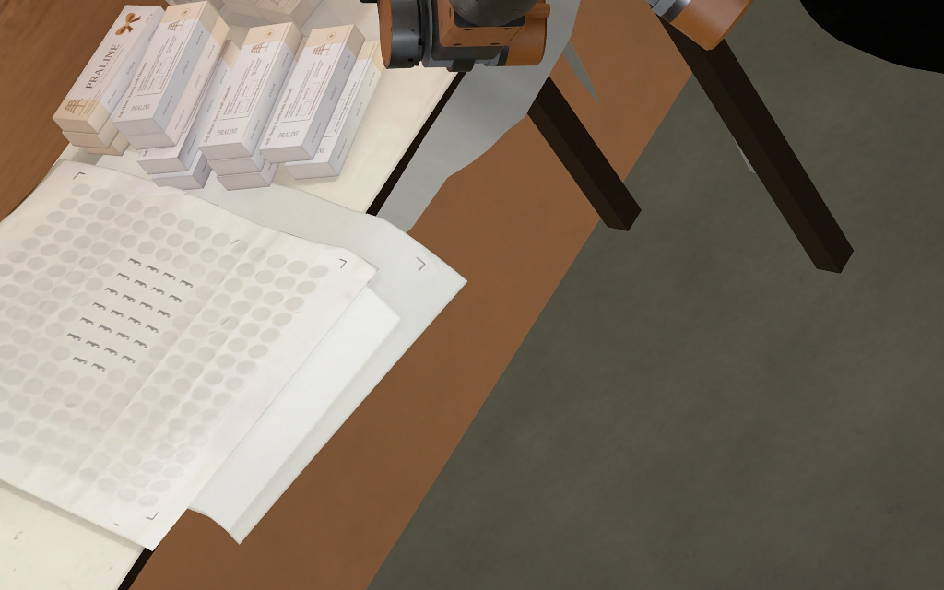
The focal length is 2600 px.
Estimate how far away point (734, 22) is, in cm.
146.7
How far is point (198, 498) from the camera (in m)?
2.27
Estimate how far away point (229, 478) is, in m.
2.27
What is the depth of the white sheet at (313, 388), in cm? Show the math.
Physical span: about 25.0 cm
Edge pixels: (210, 517), (384, 301)
Span in pixels = sqrt((384 - 210)^2 + (517 - 301)^2) = 277 px
Distance from the camera = focal length * physical span / span in pixels = 2600 * 25.0 / 277 = 234.7 cm
